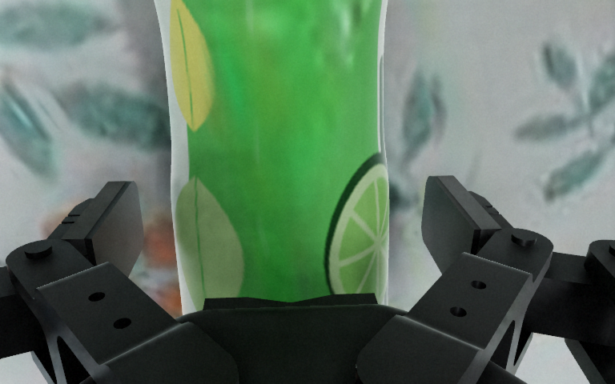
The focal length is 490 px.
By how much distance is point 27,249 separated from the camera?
0.097 metres

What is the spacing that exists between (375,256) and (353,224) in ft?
0.050

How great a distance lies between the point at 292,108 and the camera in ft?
0.331

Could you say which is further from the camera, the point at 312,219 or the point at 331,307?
the point at 312,219

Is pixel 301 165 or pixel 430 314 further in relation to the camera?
pixel 301 165

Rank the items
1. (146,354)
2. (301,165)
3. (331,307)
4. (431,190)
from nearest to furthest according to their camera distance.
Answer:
(146,354) → (331,307) → (301,165) → (431,190)

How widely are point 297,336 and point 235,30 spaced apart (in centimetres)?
5.8

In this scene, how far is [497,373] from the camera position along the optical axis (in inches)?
2.80

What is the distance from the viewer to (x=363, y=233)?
118mm

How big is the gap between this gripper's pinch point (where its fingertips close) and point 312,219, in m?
0.045

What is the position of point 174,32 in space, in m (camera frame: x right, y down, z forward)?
(-0.028, -0.034, 0.103)

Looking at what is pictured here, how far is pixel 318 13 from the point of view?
9.5 cm

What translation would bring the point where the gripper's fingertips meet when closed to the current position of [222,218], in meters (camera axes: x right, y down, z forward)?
(-0.012, 0.004, -0.042)

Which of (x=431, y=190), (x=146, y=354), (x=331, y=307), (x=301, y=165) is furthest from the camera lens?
(x=431, y=190)

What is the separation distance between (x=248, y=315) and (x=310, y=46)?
0.174ft

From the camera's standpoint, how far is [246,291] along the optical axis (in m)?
0.115

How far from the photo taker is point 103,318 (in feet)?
0.238

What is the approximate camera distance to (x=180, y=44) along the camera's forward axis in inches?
4.05

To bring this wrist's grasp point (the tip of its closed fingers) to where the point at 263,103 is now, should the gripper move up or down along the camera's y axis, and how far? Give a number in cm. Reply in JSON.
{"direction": "up", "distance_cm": 2.0}

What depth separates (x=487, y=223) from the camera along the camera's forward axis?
0.376 ft

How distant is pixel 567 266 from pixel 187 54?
9.2cm

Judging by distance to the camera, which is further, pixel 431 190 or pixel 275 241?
pixel 431 190

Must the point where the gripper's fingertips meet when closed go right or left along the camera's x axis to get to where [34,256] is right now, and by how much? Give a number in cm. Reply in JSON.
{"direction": "left", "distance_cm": 4.6}

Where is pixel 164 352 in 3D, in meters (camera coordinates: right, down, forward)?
(-0.018, 0.020, 0.062)

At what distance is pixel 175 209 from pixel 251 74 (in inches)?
1.70

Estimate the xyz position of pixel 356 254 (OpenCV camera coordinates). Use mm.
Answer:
(12, 15, 119)

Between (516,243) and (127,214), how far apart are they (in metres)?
0.098
